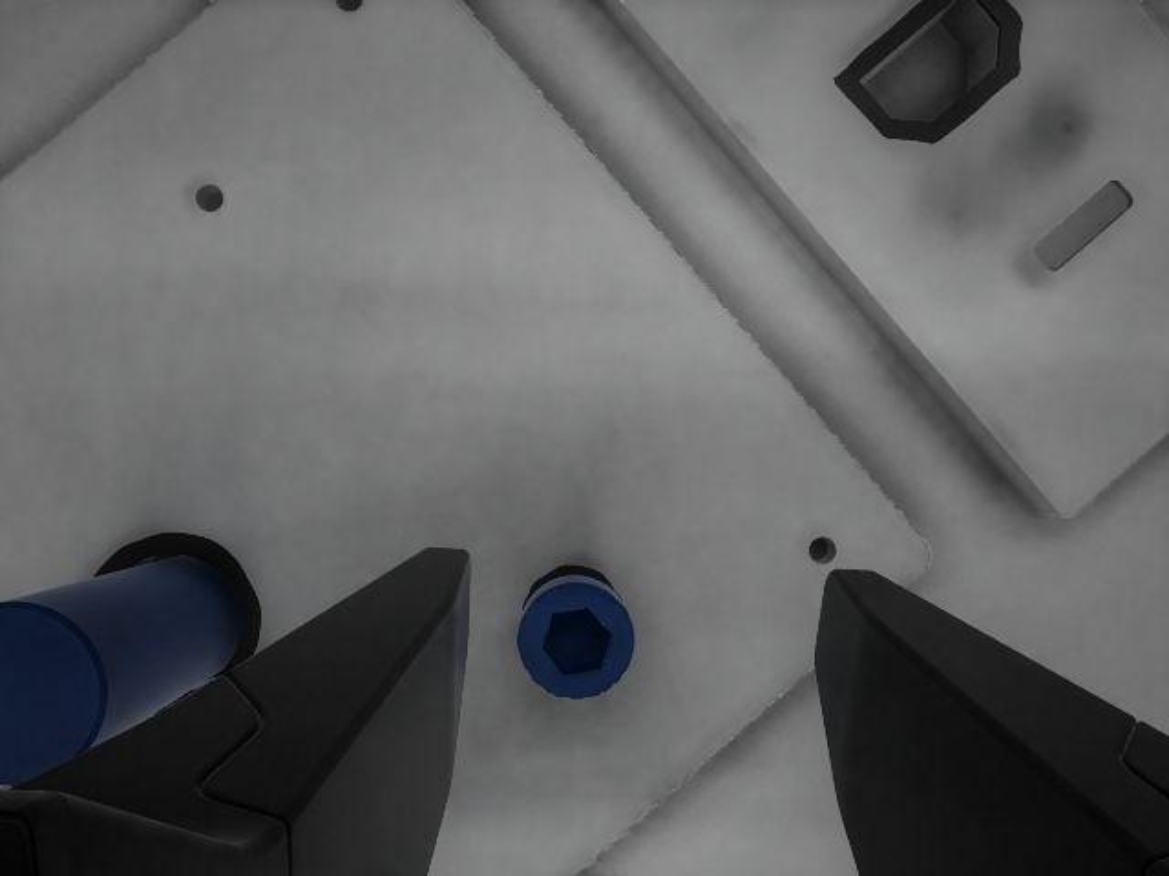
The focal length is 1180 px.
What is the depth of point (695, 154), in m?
0.156
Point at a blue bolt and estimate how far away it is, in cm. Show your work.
Pixel: (587, 656)
Edges: (576, 575), (576, 698)
Apparent size = 698 - 575 = 123 px
Actual size ≈ 1.3 cm
Distance = focal length · actual size / apparent size = 1180 · 1.3 / 123 = 12.5 cm
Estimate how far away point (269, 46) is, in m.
0.146
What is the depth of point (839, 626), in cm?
10.2
